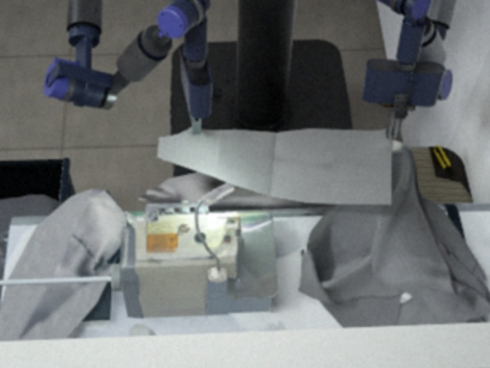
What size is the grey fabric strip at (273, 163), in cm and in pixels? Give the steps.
Real size: about 50.2 cm
Opposite edges: (167, 161), (391, 166)
Apparent size = sqrt((391 - 167)^2 + (166 - 161)^2) = 224 px
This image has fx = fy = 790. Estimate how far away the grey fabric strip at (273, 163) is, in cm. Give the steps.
Distance = focal length * real size / apparent size = 790 * 50.2 / 224 = 177.0 cm
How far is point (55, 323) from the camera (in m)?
1.71
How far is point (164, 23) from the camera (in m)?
1.46
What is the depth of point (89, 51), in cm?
171.7
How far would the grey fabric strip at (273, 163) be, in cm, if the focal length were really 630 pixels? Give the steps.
Distance = focal length * real size / apparent size = 630 * 50.2 / 224 = 141.2 cm
